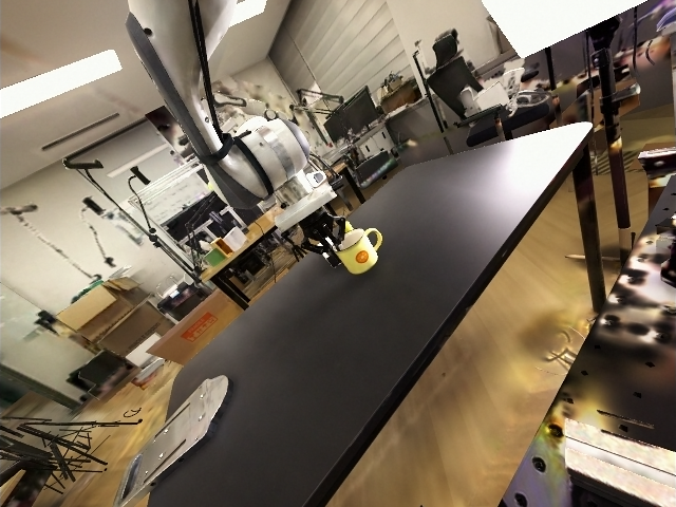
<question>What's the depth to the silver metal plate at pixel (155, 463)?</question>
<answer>495 millimeters</answer>
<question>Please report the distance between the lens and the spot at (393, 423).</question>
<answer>1009 millimeters</answer>
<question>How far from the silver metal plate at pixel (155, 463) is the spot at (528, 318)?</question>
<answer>1339 millimeters</answer>
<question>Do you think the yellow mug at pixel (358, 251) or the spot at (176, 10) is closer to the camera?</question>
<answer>The spot at (176, 10)</answer>
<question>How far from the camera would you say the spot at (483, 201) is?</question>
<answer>595 millimeters</answer>
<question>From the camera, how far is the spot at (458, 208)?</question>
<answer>630 millimeters</answer>
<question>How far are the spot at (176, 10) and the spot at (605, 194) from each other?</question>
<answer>1944 millimeters</answer>
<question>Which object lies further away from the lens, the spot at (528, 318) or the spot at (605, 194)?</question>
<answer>The spot at (605, 194)</answer>
